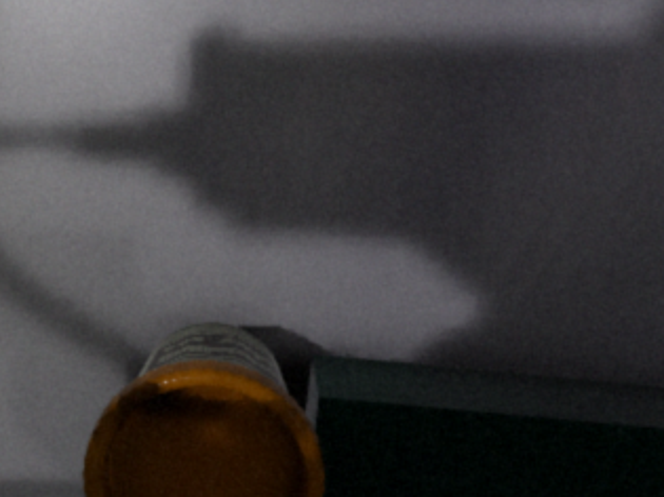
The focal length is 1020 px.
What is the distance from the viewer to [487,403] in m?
0.243

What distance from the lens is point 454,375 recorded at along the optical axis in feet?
0.855

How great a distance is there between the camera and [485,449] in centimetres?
23.8

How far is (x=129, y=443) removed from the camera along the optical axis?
0.705ft

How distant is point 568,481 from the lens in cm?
24.1

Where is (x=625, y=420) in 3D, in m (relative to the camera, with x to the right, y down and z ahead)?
(0.068, 0.040, 0.243)

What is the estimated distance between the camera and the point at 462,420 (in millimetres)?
236

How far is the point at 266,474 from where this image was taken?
218 mm

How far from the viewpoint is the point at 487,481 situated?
240 millimetres

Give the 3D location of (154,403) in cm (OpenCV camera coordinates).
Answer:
(-3.8, 3.3, 21.4)

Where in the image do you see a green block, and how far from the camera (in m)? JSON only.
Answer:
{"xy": [612, 481], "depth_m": 0.242}
